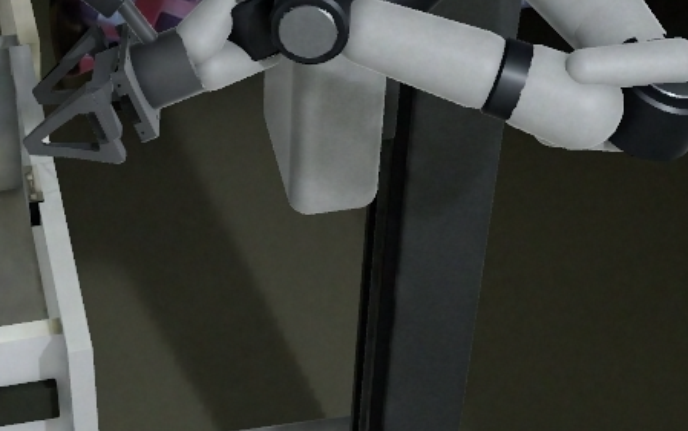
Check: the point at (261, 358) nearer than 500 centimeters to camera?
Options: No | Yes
Yes
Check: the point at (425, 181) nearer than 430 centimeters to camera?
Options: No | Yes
Yes
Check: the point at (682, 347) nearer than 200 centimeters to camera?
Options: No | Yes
No
